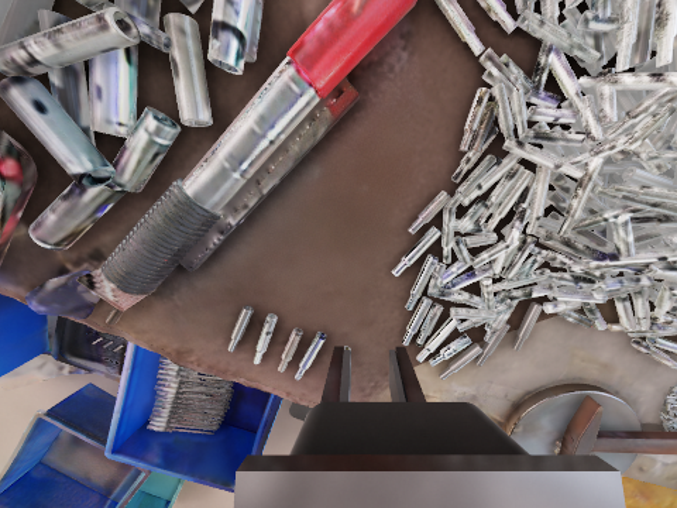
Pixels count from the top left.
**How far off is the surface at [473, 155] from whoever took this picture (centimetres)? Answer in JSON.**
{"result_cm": 18.6}

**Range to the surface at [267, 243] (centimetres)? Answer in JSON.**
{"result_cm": 22.6}

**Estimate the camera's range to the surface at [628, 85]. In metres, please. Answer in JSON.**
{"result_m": 0.147}

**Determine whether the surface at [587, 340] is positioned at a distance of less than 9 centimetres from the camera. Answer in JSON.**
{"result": false}

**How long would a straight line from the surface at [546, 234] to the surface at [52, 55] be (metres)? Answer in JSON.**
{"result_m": 0.335}

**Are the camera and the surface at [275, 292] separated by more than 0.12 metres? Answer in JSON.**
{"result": true}

